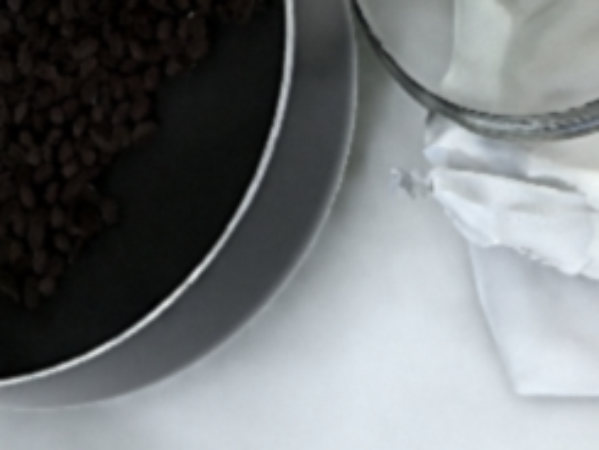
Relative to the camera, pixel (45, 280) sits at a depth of 2.02 m.
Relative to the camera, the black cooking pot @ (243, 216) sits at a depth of 1.89 m.
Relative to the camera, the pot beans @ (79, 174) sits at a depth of 2.02 m.
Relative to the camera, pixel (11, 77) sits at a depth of 2.03 m.
